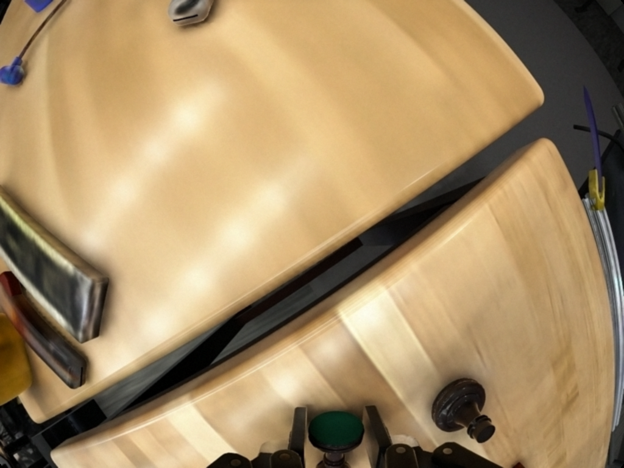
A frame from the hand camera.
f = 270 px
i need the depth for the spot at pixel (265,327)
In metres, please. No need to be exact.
About 1.05 metres from the camera.

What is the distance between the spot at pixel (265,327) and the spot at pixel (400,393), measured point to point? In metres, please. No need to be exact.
It's about 1.00 metres.

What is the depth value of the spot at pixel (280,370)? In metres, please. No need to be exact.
The spot at pixel (280,370) sits about 0.13 metres away.

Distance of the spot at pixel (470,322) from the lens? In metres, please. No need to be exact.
Depth: 0.13 metres.

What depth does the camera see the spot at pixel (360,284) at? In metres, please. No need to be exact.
That's 0.14 metres.

